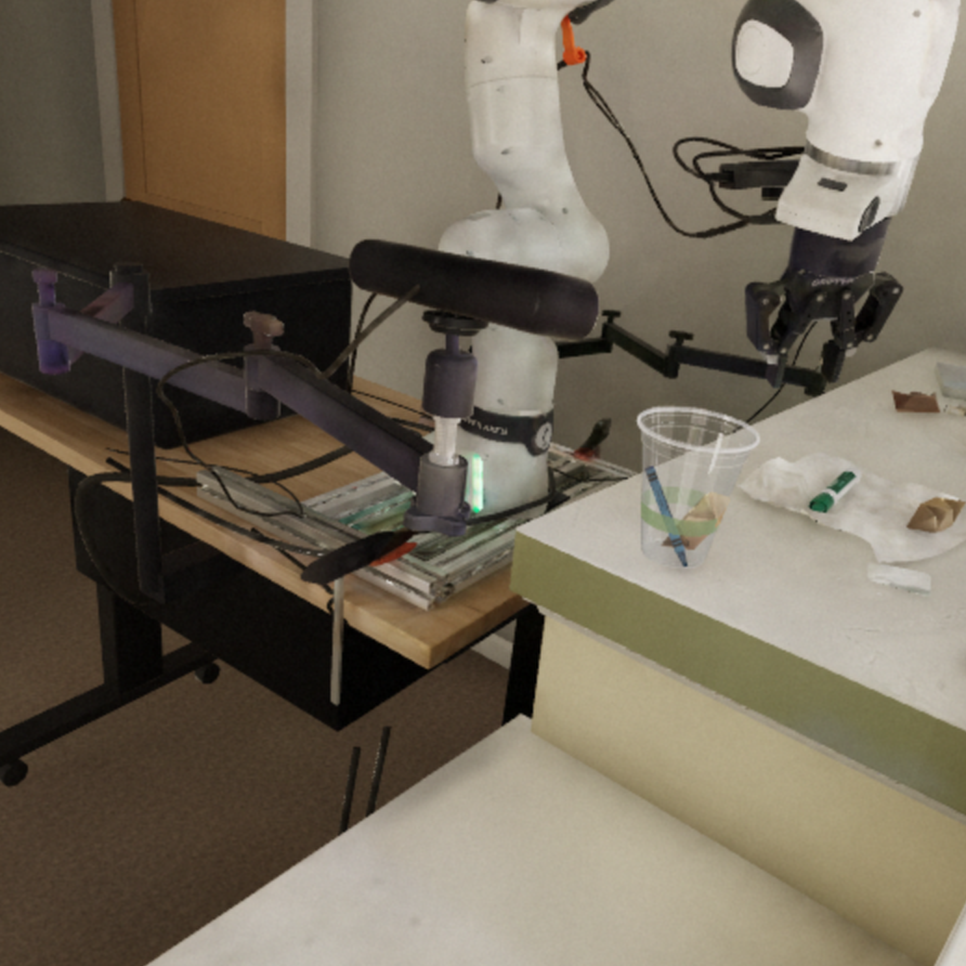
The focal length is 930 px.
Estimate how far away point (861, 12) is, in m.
0.658
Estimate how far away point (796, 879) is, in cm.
72.3
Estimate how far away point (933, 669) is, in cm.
63.8
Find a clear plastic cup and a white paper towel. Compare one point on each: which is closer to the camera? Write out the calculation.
Clear plastic cup: pixel (704, 461), depth ≈ 68.2 cm
White paper towel: pixel (866, 500), depth ≈ 89.0 cm
Comparison: 68.2 < 89.0
Closer: clear plastic cup
